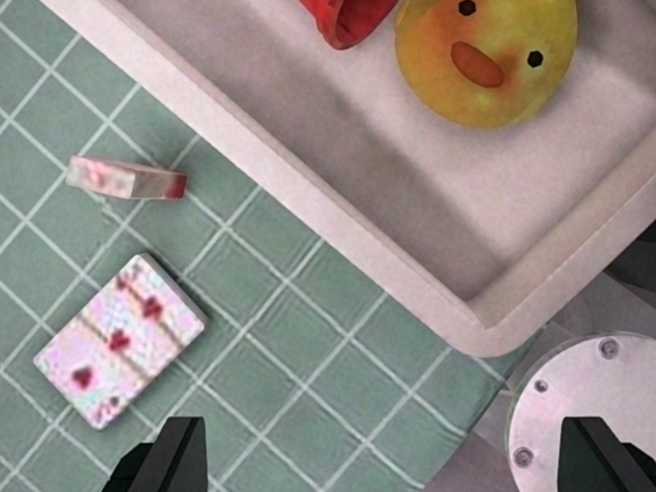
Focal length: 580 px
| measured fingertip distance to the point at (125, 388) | 0.249 m. |
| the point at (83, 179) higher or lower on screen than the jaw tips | Higher. |
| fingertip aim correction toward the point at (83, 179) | 0.132 m to the left, 0.033 m up. |
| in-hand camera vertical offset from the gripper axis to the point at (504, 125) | 0.070 m up. |
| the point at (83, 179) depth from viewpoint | 0.273 m. |
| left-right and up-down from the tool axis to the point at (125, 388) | 0.134 m to the left, 0.093 m down. |
